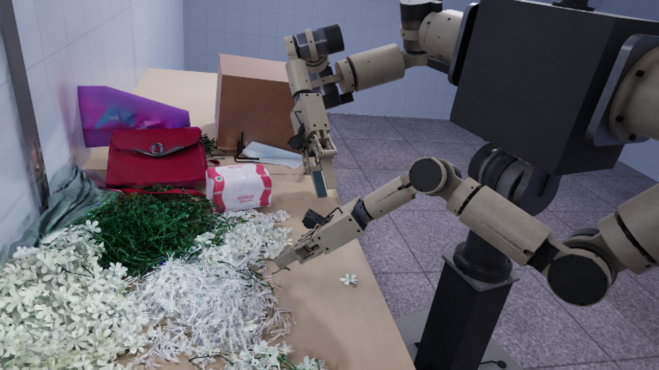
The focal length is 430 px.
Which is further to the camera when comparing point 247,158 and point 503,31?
point 247,158

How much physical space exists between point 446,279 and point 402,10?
694 mm

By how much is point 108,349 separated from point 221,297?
173 mm

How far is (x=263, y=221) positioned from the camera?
3.243 feet

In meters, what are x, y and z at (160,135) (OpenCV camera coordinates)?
(-0.414, -0.120, 1.062)

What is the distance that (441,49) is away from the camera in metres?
1.030

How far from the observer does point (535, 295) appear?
2.129 meters

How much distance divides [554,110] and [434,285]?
1.484 m

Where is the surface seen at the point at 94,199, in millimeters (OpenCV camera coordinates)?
(-499, 32, 924)

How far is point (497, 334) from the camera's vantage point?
1853 millimetres

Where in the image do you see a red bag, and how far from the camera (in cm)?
[169,158], 105.4 cm

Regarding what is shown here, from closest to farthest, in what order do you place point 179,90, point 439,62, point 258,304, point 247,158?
point 258,304, point 439,62, point 247,158, point 179,90

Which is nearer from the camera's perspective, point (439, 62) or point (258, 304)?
point (258, 304)

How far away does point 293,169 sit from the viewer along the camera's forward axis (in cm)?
126.9

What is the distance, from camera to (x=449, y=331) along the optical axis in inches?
43.02

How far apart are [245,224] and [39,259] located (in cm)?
36.1

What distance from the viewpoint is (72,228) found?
76.7 centimetres

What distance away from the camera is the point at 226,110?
122.2cm
